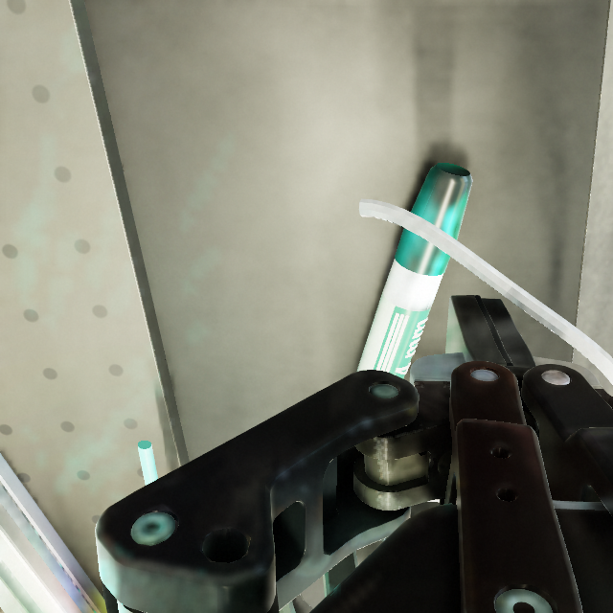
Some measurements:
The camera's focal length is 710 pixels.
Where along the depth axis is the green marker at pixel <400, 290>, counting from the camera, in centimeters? 23.9 cm
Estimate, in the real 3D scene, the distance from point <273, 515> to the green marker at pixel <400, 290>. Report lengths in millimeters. 147 mm
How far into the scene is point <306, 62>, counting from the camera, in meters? 0.220 m
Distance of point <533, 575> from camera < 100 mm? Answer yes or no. yes
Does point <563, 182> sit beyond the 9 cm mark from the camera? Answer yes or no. yes
